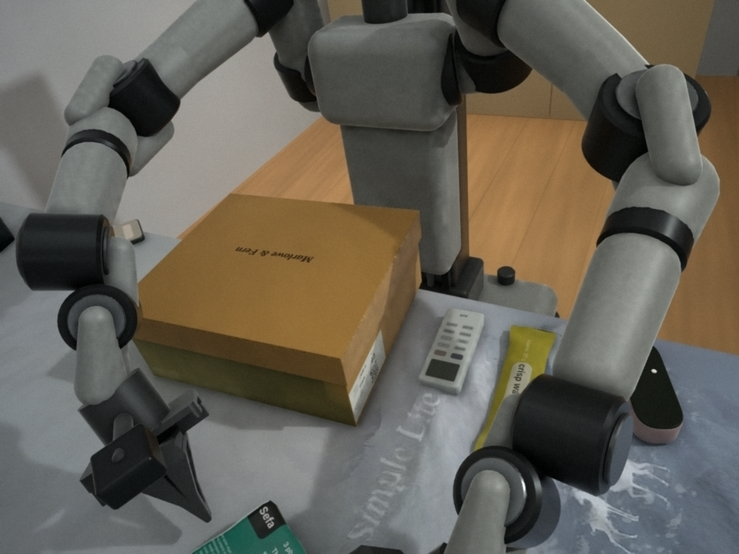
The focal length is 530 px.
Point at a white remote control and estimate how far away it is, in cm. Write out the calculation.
Location: (447, 348)
Endpoints: (433, 342), (472, 356)
Apparent size = sqrt((472 - 433)^2 + (356 - 342)^2) = 41 px
Real size: about 4.8 cm
Depth = focal length * real size / apparent size = 530 * 4.8 / 41 = 62.0 cm
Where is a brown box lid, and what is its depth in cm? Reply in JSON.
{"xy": [229, 288], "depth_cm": 59.3}
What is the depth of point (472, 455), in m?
0.35
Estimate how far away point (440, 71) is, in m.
0.67
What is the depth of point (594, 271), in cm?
38.3
